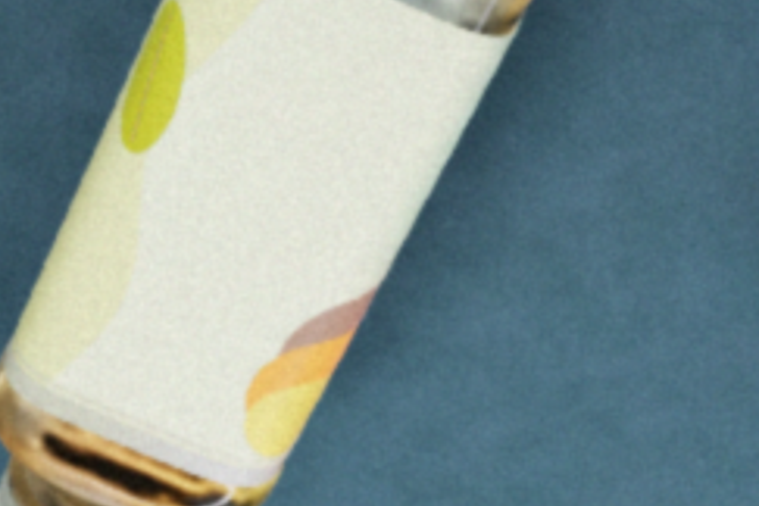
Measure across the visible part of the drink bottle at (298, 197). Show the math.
True size ≈ 5.7 cm
Edges: (115, 107), (399, 248)
Size in the image = sqrt((399 - 115)^2 + (248 - 107)^2) = 317 px
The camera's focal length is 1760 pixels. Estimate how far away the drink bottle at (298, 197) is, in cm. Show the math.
Depth = focal length * true size / size in the image = 1760 * 5.7 / 317 = 31.6 cm
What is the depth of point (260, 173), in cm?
31.0
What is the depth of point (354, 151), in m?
0.308
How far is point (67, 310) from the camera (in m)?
0.324
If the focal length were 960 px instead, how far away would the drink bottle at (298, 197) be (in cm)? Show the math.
Depth = focal length * true size / size in the image = 960 * 5.7 / 317 = 17.3 cm
